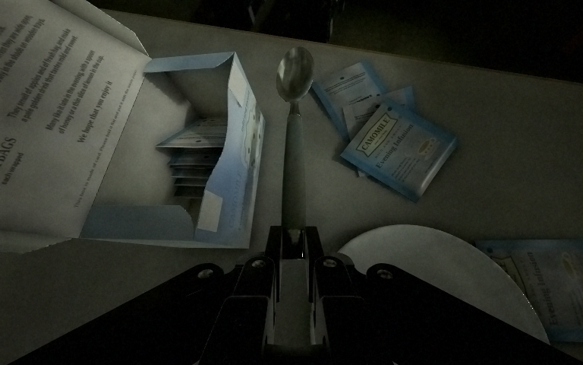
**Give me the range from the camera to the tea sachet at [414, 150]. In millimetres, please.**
Estimated at 180 mm.

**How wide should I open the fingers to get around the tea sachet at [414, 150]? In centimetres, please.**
Around 7.3 cm across.

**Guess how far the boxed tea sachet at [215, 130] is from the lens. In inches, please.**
The boxed tea sachet at [215, 130] sits about 6.8 in away.

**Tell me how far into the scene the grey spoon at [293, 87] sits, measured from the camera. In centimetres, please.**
Estimated at 16.8 cm.

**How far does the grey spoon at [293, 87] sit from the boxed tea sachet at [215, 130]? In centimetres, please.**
7.3 cm or so.

